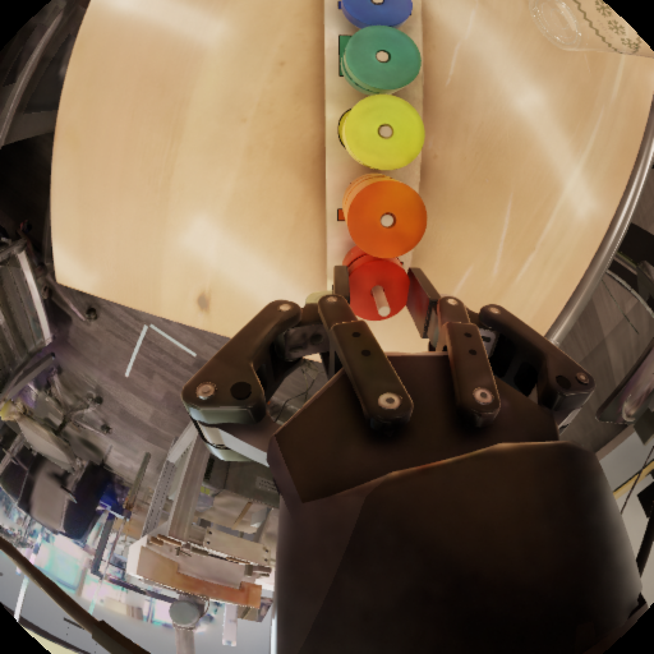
**Could you work out the distance between the spot at (560, 339) and the orange disc near (382, 202)? No need to be exact.**
28 centimeters

**Which is farther away in this picture, the yellow disc near (408, 150) or the spot at (406, 314)?**
the spot at (406, 314)

**Is the spot at (307, 277) nearer to the point the photo was taken from than the green disc near (381, 77)?**
no

**How distant is the green disc near (381, 77) from the yellow disc near (408, 150)? No need to be exact.**
4 centimeters

**Given the spot at (98, 91) and the spot at (417, 391), return the one farther from the camera.**
the spot at (98, 91)

**From the camera's point of view, which is nearer: the orange disc near (382, 202) or the spot at (560, 339)?**
the orange disc near (382, 202)

**how far is the spot at (417, 391) from the spot at (98, 91) in real life
No need to be exact.**
25 centimeters

